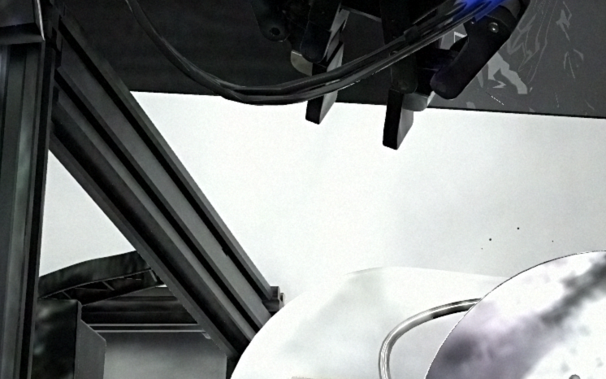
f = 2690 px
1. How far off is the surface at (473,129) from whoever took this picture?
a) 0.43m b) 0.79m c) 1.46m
c)
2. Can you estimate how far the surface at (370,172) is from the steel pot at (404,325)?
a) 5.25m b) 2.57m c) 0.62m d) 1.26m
c)
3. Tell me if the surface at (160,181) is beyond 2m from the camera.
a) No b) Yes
a)
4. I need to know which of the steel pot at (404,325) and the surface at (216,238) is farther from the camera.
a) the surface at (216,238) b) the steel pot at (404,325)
a)
